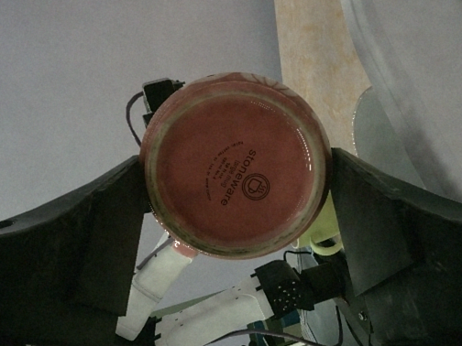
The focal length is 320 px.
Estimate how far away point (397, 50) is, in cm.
12.1
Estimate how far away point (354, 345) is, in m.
0.65
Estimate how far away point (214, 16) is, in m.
0.67
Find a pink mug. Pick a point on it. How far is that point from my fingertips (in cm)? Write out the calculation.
Where the fingertips would meet: at (235, 149), depth: about 14.4 cm
Pink mug: at (235, 136), depth: about 13.5 cm
Ahead = object depth - fingertip depth = 13.5 - 14.4 = -0.9 cm
Right of the fingertips: about 0.0 cm
Down from the fingertips: about -0.5 cm
Total distance = sqrt(ahead^2 + right^2 + down^2) = sqrt((-0.9)^2 + 0.0^2 + (-0.5)^2) = 1.0 cm
